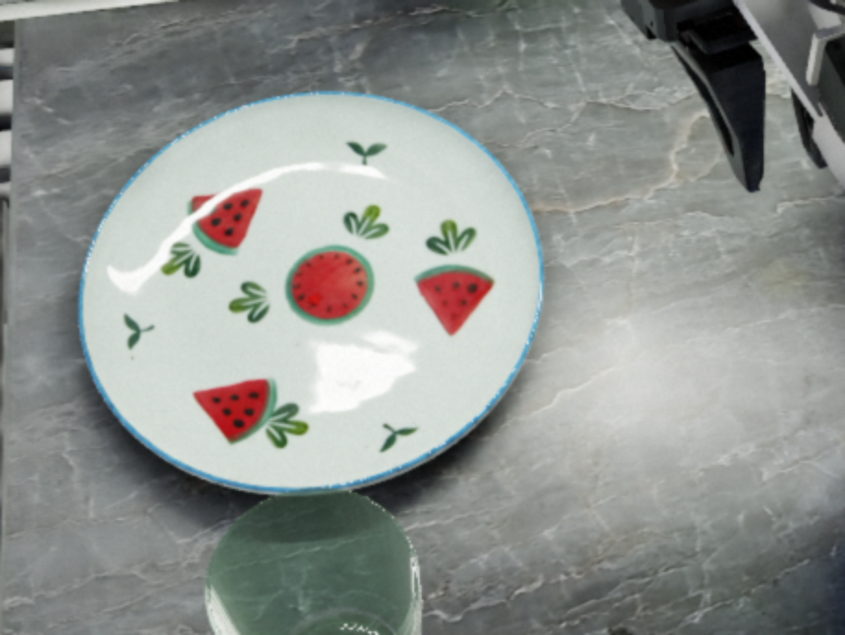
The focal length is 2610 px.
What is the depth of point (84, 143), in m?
1.226
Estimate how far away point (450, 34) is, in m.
1.235
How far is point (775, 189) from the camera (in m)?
1.173
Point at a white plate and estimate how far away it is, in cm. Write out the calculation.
Pixel: (265, 373)
Edge pixels: (77, 304), (543, 279)
Apparent size = √((543 − 77)² + (304 − 279)²) = 467 px
Real size ≈ 20.7 cm
Distance from the camera = focal length × real size ÷ apparent size = 2610 × 20.7 ÷ 467 = 115.7 cm
